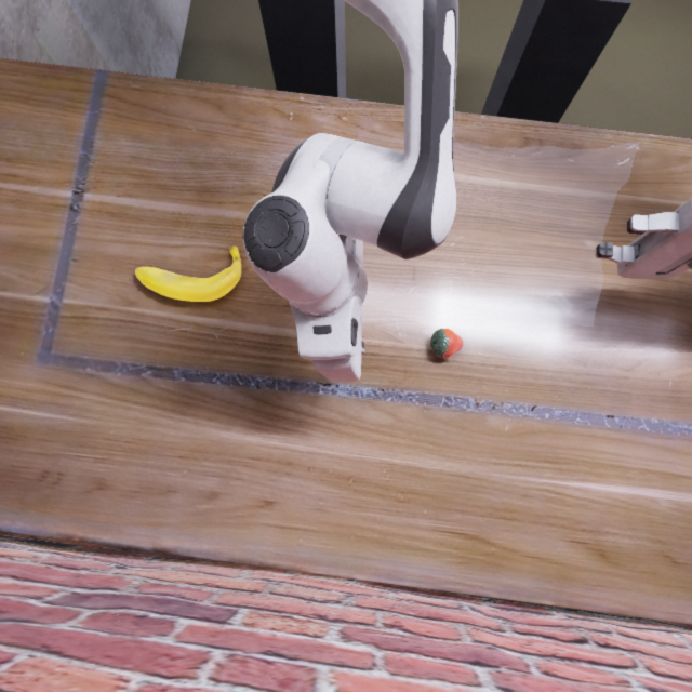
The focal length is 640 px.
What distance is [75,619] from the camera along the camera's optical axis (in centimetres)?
60.9

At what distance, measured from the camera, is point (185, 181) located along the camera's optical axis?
1012mm

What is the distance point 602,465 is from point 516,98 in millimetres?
829

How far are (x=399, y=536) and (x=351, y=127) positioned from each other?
639 mm

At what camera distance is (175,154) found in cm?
102.0

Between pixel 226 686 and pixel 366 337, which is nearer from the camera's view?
pixel 226 686

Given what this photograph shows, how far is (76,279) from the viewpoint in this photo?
0.985 meters

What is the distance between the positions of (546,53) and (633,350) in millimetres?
619

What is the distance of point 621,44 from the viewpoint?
2.008 m

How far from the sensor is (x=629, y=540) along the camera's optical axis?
2.987 ft

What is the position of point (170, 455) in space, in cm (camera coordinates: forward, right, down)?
(93.7, -25.8, 16.1)

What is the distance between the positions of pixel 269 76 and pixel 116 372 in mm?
1369

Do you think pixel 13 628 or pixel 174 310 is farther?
pixel 174 310

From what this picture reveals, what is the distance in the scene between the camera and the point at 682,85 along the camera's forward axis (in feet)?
6.500

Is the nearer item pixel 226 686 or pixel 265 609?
pixel 226 686

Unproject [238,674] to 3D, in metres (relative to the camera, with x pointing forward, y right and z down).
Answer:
(0.518, -0.087, 0.266)

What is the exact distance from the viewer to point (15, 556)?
2.630 ft

